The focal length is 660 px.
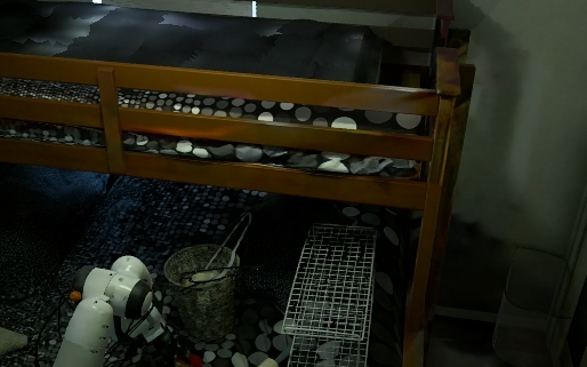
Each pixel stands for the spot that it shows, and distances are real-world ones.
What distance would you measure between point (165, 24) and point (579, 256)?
7.104 feet

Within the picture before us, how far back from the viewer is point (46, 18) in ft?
9.04

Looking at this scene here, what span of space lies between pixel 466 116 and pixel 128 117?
3.643 ft

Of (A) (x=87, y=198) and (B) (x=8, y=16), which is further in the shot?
(A) (x=87, y=198)

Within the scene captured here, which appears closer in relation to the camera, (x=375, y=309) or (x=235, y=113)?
(x=235, y=113)

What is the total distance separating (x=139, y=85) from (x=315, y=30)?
2.939 ft

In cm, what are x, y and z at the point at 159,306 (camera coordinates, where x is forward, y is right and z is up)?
(214.3, -43.2, -39.7)

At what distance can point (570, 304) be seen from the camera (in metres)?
3.22

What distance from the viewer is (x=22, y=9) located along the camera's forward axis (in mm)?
2809

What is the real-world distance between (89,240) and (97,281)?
49.30 inches

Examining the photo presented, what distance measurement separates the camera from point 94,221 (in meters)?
3.06

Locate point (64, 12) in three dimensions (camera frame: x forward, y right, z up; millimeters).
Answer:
(2817, -981, 734)

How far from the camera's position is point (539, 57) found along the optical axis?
9.378ft

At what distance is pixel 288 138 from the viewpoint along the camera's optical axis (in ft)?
6.67

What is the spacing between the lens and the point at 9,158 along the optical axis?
2.28 metres

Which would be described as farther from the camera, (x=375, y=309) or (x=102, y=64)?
(x=375, y=309)

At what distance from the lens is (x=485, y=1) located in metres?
2.77

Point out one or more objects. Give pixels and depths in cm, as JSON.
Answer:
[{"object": "dark speckled bedding", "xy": [22, 220], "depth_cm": 292.1}, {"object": "wicker basket", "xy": [192, 300], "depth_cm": 235.4}, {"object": "red bowl", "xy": [194, 361], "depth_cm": 234.8}]
